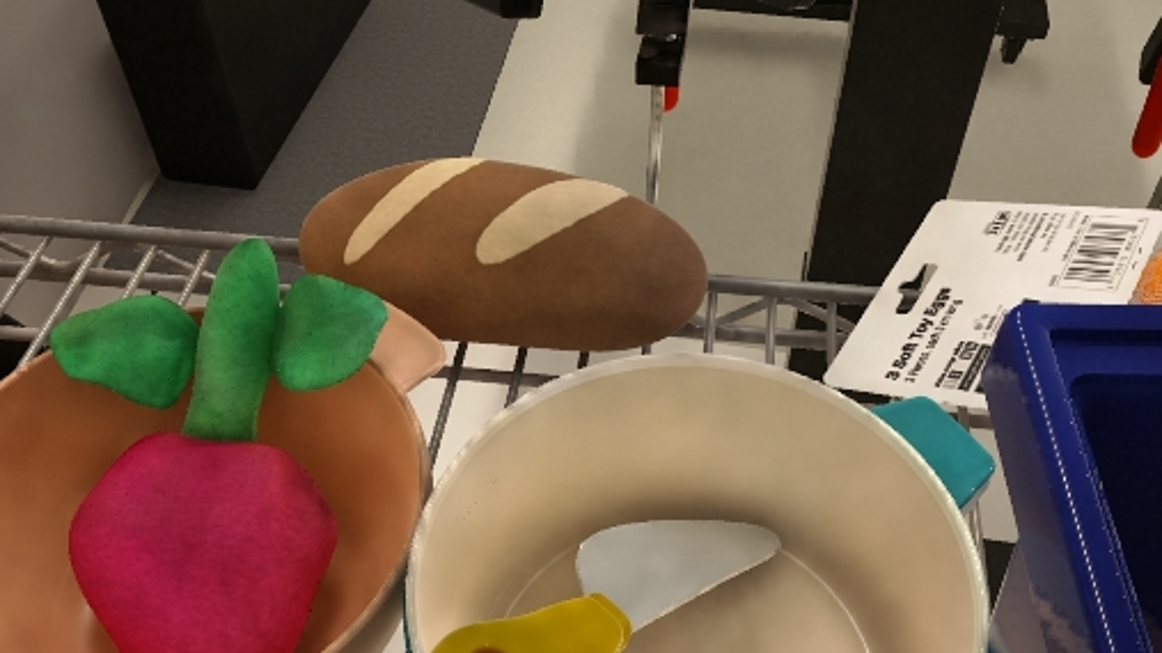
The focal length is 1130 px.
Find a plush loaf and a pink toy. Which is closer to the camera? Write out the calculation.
Plush loaf: at (537, 271), depth ≈ 33.4 cm
Pink toy: at (156, 557), depth ≈ 26.3 cm
Comparison: 26.3 < 33.4
Closer to the camera: pink toy
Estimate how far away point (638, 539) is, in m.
0.281
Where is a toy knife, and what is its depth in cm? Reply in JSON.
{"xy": [606, 617], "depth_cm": 24.2}
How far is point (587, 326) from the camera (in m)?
0.337
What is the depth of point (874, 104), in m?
0.674
